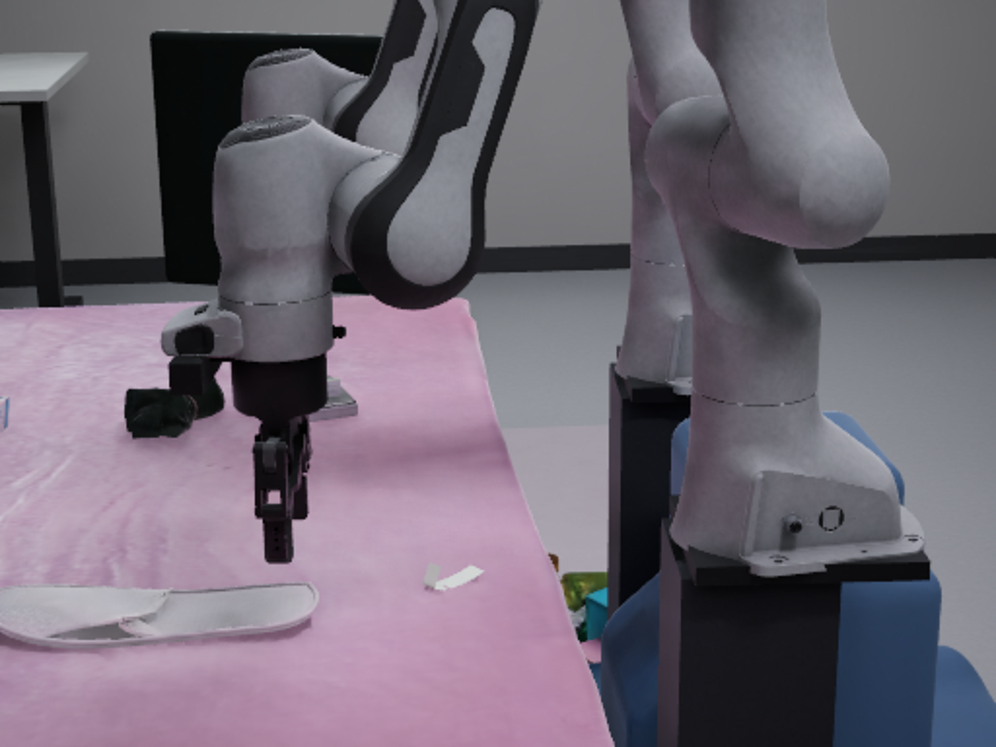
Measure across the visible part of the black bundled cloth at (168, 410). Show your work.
Real size ≈ 11.6 cm
Edges: (124, 417), (225, 403)
Size in the image = √((225 − 124)² + (417 − 403)²) = 102 px
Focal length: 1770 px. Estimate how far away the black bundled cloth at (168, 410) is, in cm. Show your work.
Depth = focal length × real size / size in the image = 1770 × 11.6 / 102 = 201.3 cm
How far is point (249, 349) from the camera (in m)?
1.342
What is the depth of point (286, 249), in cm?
132.0
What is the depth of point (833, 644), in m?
1.554
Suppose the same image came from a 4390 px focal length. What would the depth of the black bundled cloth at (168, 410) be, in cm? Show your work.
Depth = focal length × real size / size in the image = 4390 × 11.6 / 102 = 499.3 cm
